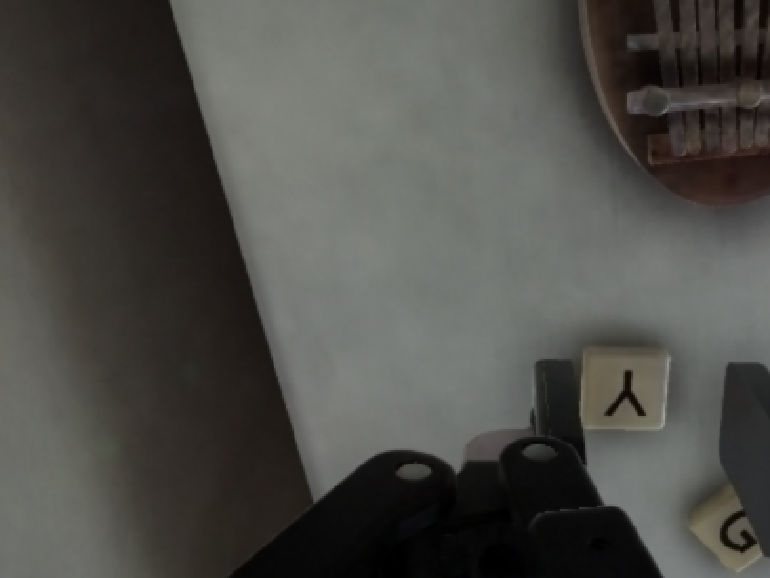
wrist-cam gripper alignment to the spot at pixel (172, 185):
13.6 cm to the left; 2.1 cm up.
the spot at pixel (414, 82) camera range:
17.7 cm.
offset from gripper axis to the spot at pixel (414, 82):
4.6 cm to the left; 6.1 cm up.
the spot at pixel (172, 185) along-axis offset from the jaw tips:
12.5 cm.
